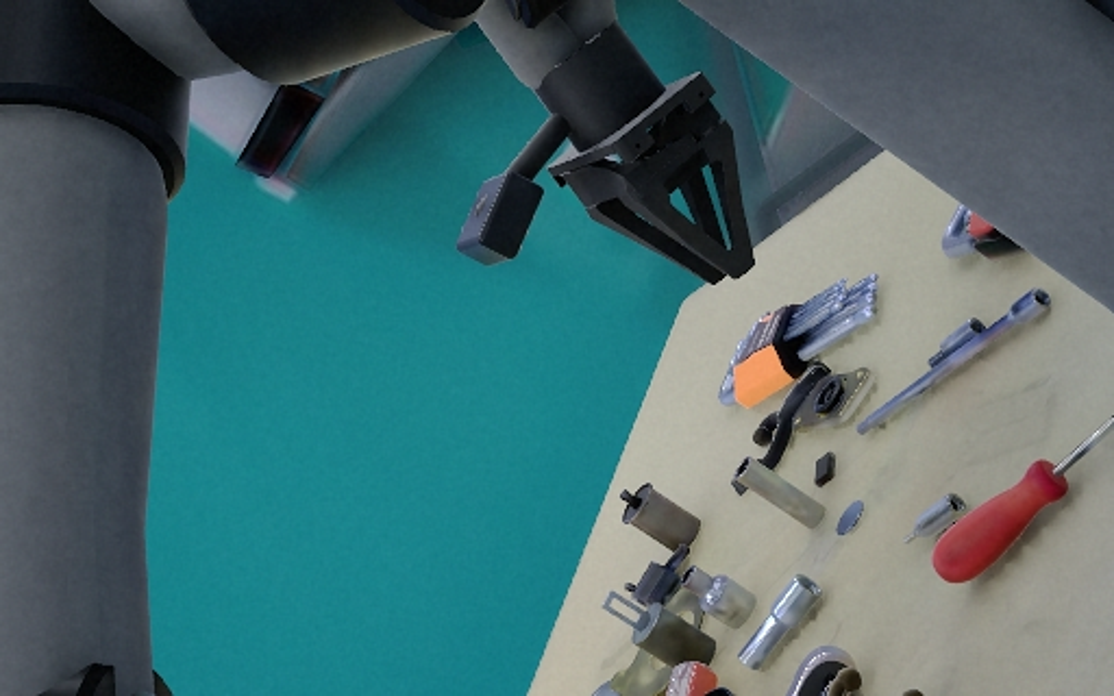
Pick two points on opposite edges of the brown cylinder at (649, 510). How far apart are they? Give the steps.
Actual span: about 5.0 cm
Opposite edges: (621, 493), (695, 538)
Span in the image = sqrt((695 - 621)^2 + (538 - 493)^2) = 87 px
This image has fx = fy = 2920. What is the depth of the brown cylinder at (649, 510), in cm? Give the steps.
Distance = focal length * actual span / span in the image = 2920 * 5.0 / 87 = 167.8 cm
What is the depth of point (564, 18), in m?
1.50
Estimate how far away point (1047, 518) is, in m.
1.29
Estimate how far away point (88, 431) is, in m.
0.80
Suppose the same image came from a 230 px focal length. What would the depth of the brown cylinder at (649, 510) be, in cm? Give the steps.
Distance = focal length * actual span / span in the image = 230 * 5.0 / 87 = 13.2 cm
